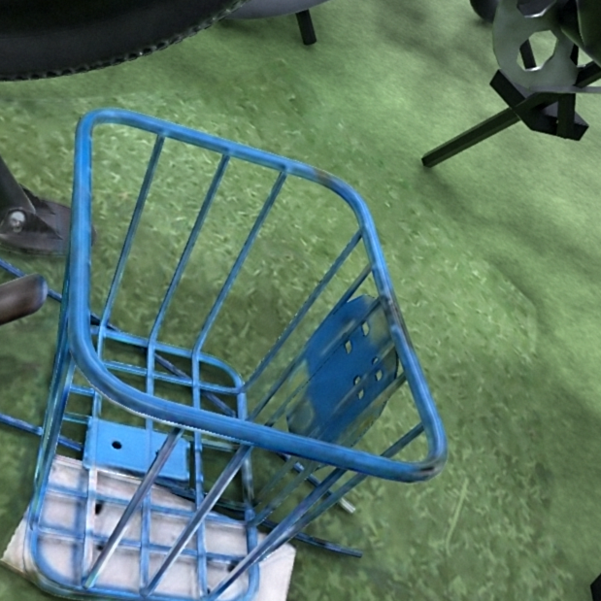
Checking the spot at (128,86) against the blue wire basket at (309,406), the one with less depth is the blue wire basket at (309,406).
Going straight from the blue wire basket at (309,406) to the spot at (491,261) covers 47 cm.
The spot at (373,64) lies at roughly 131 cm from the camera.
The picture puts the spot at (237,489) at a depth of 63 cm.
